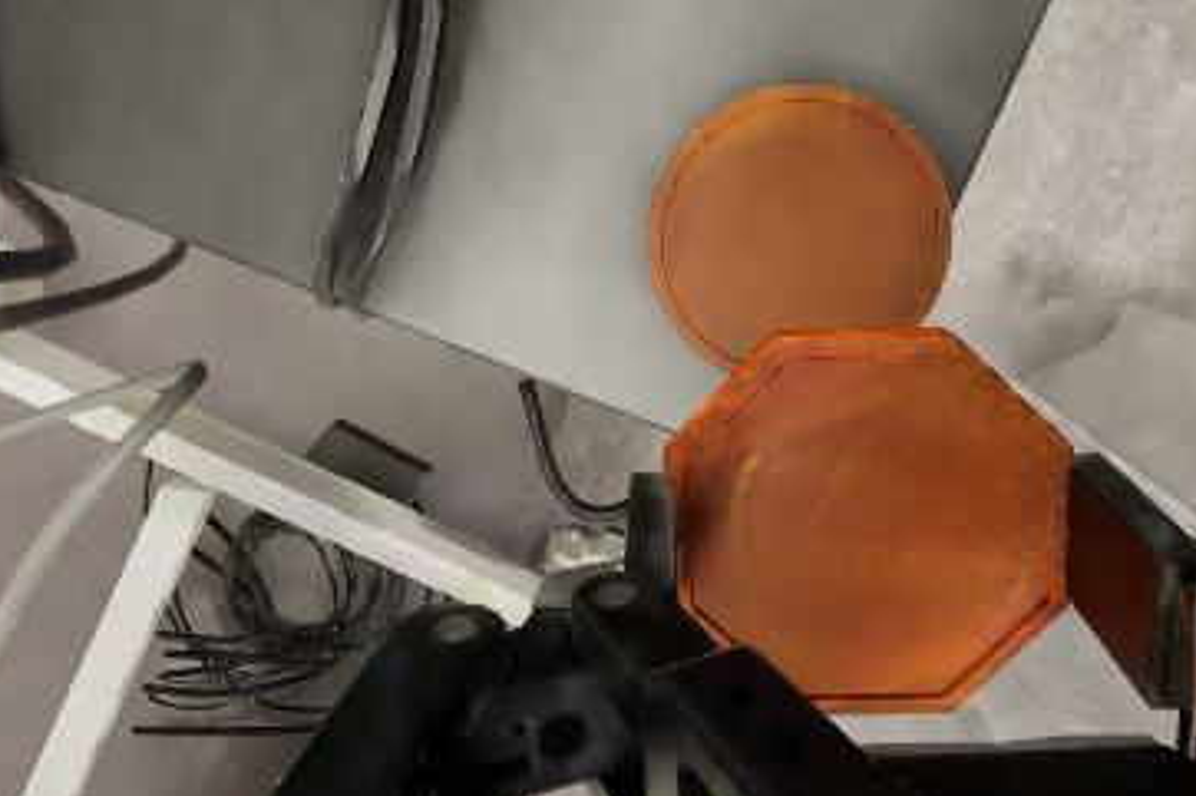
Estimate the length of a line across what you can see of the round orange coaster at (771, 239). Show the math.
True size ≈ 6.6 cm
Opposite edges: (648, 258), (944, 180)
Size in pixels = √((944 − 648)² + (258 − 180)²) = 306 px
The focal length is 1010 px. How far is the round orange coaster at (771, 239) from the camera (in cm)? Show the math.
Depth = focal length × true size ÷ size in pixels = 1010 × 6.6 ÷ 306 = 21.8 cm
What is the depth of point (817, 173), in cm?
22.0
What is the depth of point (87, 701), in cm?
96.8
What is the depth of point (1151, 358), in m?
0.936
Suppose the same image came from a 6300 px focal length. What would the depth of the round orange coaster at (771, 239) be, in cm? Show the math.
Depth = focal length × true size ÷ size in pixels = 6300 × 6.6 ÷ 306 = 135.9 cm
